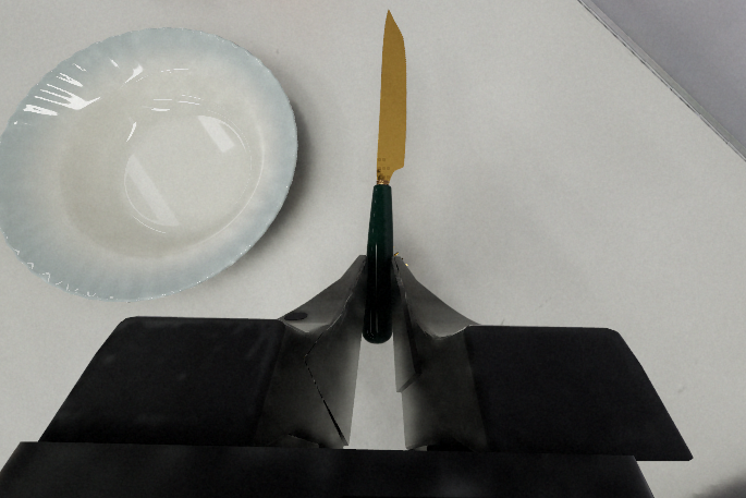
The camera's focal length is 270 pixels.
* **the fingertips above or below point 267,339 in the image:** above
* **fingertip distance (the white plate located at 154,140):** 23.9 cm
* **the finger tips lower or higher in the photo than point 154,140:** lower
